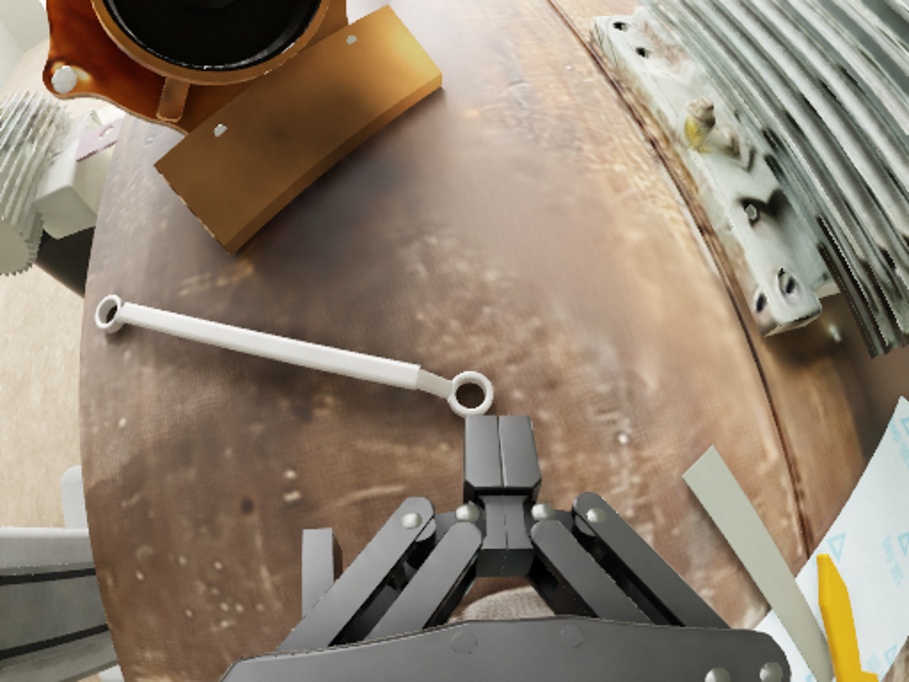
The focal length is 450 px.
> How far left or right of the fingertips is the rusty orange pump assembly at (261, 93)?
left: 0.117m
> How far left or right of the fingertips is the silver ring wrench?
left: 0.039m
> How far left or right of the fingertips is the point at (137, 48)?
left: 0.161m
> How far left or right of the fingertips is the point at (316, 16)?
left: 0.085m
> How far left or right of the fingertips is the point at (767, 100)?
right: 0.151m
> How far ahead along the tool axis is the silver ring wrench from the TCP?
0.066m
